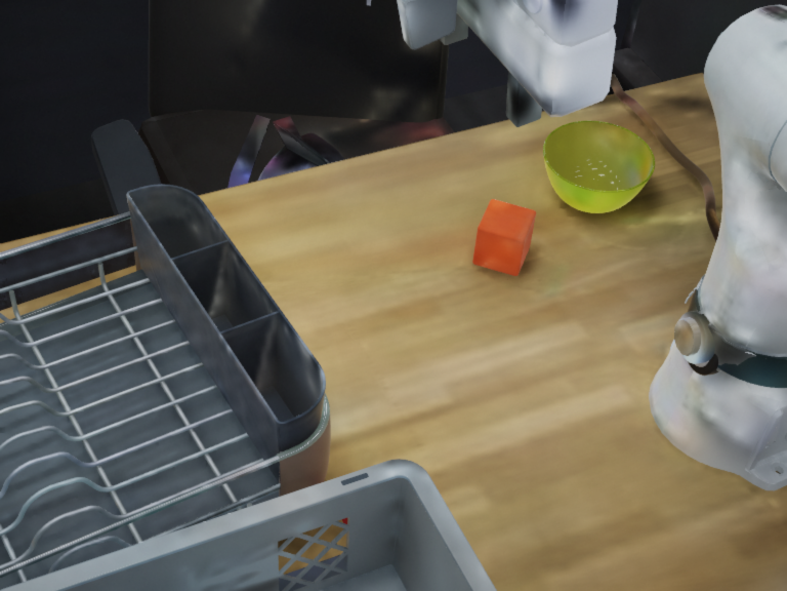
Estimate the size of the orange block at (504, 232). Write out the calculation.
Physical size ~ 7.0 cm
Edges: (494, 269), (513, 204)
Size in the image = sqrt((513 - 494)**2 + (269 - 204)**2) = 68 px
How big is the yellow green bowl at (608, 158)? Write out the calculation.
Physical size ~ 12.1 cm
Edges: (545, 167), (654, 167)
Size in the image = 654 - 545 = 109 px
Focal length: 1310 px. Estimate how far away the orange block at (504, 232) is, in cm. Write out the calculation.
Depth = focal length * physical size / size in the image = 1310 * 7.0 / 68 = 134.9 cm
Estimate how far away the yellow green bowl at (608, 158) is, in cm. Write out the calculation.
Depth = focal length * physical size / size in the image = 1310 * 12.1 / 109 = 145.4 cm
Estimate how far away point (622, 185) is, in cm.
145.0
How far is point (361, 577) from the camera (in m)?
1.082
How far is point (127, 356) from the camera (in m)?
1.190
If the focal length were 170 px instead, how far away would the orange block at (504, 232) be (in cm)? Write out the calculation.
Depth = focal length * physical size / size in the image = 170 * 7.0 / 68 = 17.5 cm
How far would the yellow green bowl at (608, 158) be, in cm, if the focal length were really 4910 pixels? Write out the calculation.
Depth = focal length * physical size / size in the image = 4910 * 12.1 / 109 = 545.1 cm
